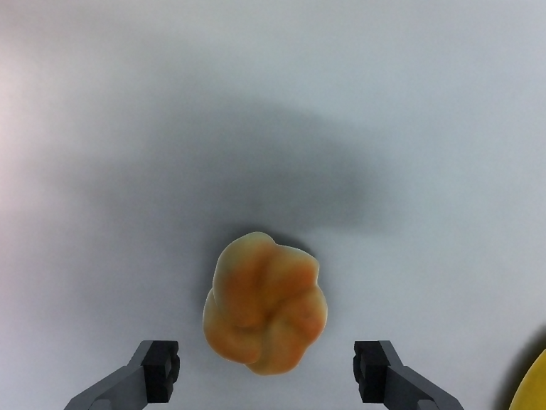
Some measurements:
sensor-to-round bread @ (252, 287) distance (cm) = 21.1
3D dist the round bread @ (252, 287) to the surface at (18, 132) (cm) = 19.0
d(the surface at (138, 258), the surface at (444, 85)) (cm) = 24.4
